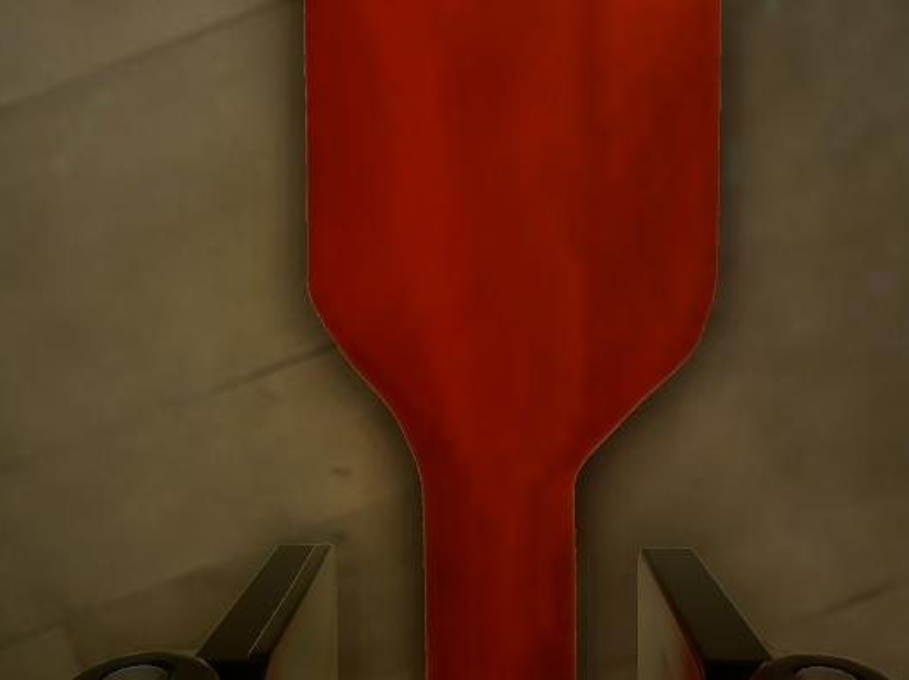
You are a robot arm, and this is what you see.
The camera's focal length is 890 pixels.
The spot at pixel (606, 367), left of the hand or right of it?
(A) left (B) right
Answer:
B
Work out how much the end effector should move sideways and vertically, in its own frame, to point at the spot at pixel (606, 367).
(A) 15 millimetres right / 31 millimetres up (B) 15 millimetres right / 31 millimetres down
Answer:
A
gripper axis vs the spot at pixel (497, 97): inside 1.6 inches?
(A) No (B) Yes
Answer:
A
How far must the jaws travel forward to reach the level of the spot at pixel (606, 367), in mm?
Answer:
5 millimetres
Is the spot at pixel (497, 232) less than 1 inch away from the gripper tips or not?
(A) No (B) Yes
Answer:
A
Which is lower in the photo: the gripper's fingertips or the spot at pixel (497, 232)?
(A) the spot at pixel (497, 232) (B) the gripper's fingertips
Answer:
B
